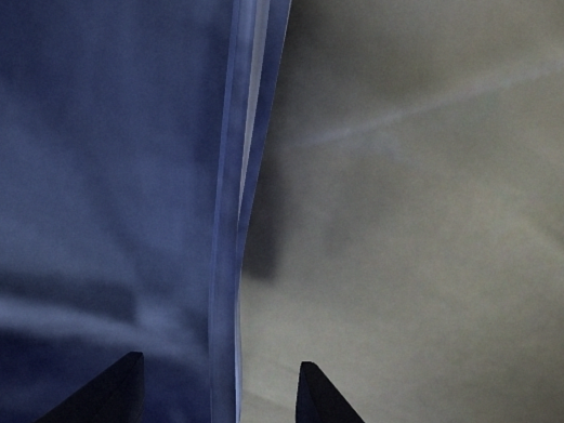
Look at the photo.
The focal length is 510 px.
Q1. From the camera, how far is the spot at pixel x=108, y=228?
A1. 3.8 in.

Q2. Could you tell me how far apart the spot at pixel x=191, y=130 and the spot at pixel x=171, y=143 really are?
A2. 0.2 in.

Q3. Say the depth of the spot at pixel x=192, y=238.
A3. 3.7 in.

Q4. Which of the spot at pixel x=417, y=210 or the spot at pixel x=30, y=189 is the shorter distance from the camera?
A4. The spot at pixel x=30, y=189.

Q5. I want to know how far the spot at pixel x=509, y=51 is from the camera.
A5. 3.5 in.

